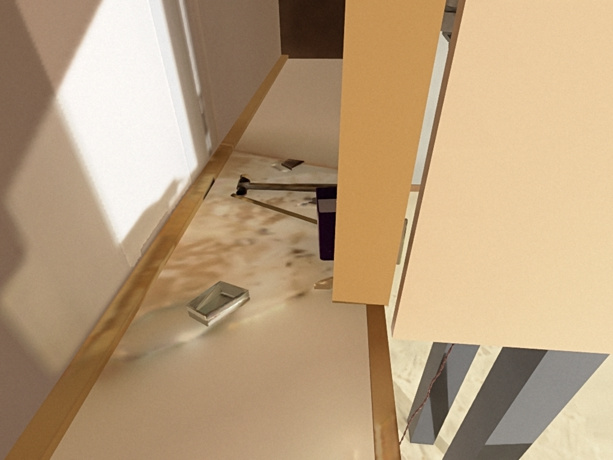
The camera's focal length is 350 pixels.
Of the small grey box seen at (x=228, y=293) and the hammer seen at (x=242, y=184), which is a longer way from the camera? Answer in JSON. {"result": "hammer"}
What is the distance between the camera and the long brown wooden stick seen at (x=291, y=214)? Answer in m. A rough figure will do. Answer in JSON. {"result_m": 0.69}
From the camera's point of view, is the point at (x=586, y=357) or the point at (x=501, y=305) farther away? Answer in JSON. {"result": "point at (x=586, y=357)"}
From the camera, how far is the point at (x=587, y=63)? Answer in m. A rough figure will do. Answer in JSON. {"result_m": 0.33}
